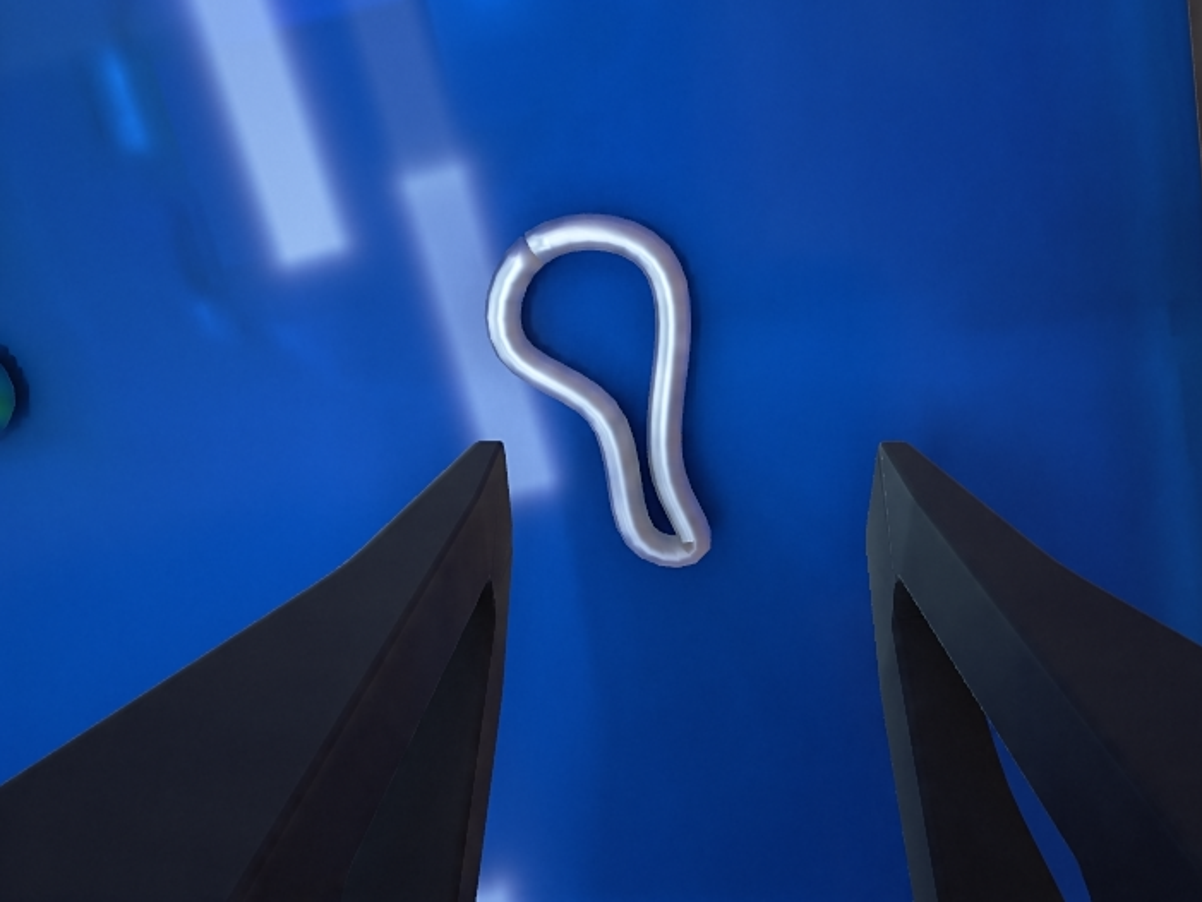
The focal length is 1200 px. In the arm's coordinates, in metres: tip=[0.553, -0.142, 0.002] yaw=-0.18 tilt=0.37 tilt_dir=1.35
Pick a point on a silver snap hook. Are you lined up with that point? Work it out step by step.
Silver snap hook: pixel (676, 345)
Where the gripper would land: (682, 428)
Gap right in the picture ≈ -0.001 m
Gap up in the picture ≈ 0.012 m
Picture right, in the arm's axes = (cos(yaw), sin(yaw)) = (cos(-0.18), sin(-0.18)) = (0.984, -0.179)
Picture up, in the arm's axes = (-sin(yaw), cos(yaw)) = (0.179, 0.984)
Move = gap right × picture right + gap up × picture up = -0.001 × (0.984, -0.179) + 0.012 × (0.179, 0.984) = (0.001, 0.012) m
Target = tip + move = (0.553, -0.142) + (0.001, 0.012) = (0.554, -0.130) m
Length of the move = √(0.001² + 0.012²) = 0.012 m
Lined up (within 0.02 m)? 0.012 < 0.02, so yes
